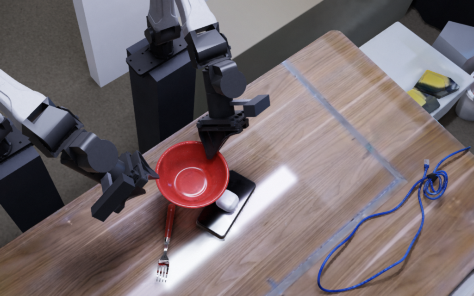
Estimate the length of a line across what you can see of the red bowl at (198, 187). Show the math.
Actual size ~ 16.2 cm
Edge pixels: (159, 158), (223, 192)
Apparent size = sqrt((223 - 159)**2 + (192 - 158)**2) = 72 px
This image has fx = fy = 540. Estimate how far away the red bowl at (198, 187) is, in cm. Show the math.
Distance from the camera = focal length * actual size / apparent size = 540 * 16.2 / 72 = 121.5 cm
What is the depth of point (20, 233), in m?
2.105
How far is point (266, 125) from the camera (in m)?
1.431
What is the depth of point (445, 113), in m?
2.561
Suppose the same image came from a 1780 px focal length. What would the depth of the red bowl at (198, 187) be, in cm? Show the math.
Distance from the camera = focal length * actual size / apparent size = 1780 * 16.2 / 72 = 400.5 cm
